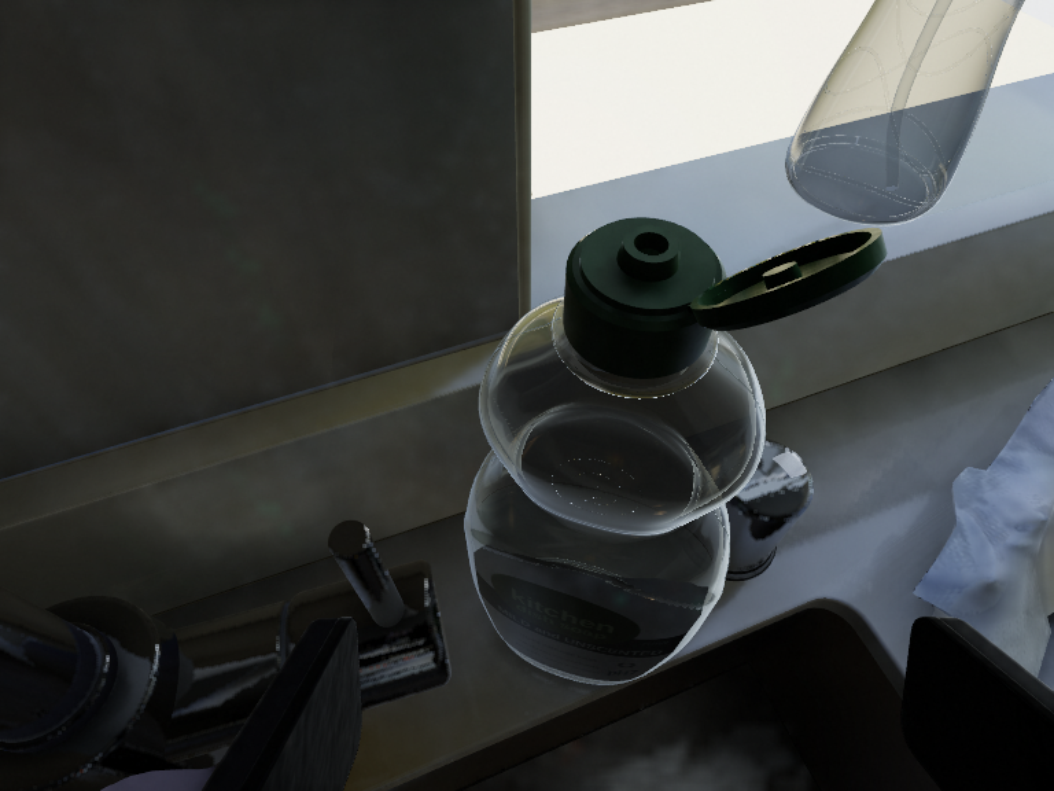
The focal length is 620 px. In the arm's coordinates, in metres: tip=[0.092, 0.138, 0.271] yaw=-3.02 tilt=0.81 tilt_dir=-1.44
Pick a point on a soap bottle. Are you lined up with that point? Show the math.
Soap bottle: at (571, 518)
Spot straight below the gripper: (555, 785)
Gap right in the image: about -0.005 m (measured parallel to the ground, though from here the point appears right of the landing spot)
Gap up in the image: about 0.034 m
Image right, in the arm's axes = (cos(yaw), sin(yaw)) = (cos(-3.02), sin(-3.02)) = (-0.993, -0.121)
Image up, in the arm's axes = (-sin(yaw), cos(yaw)) = (0.121, -0.993)
Move = gap right * image right + gap up * image up = -0.005 * (-0.993, -0.121) + 0.034 * (0.121, -0.993) = (0.009, -0.033) m
New position = tip + move = (0.092, 0.138) + (0.009, -0.033) = (0.101, 0.105) m
Length of the move = sqrt(0.009^2 + (-0.033)^2) = 0.034 m
Lined up (within 0.02 m)? 0.034 >= 0.02, so no
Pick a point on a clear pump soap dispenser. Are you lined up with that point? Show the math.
Clear pump soap dispenser: at (943, 59)
Spot straight below the gripper: (555, 785)
Gap right in the image: about 0.144 m
Gap up in the image: about 0.214 m
Image right, in the arm's axes = (cos(yaw), sin(yaw)) = (cos(-3.02), sin(-3.02)) = (-0.993, -0.121)
Image up, in the arm's axes = (-sin(yaw), cos(yaw)) = (0.121, -0.993)
Move = gap right * image right + gap up * image up = 0.144 * (-0.993, -0.121) + 0.214 * (0.121, -0.993) = (-0.117, -0.230) m
New position = tip + move = (0.092, 0.138) + (-0.117, -0.230) = (-0.025, -0.092) m
Length of the move = sqrt((-0.117)^2 + (-0.230)^2) = 0.258 m
Lined up (within 0.02 m)? 0.258 >= 0.02, so no
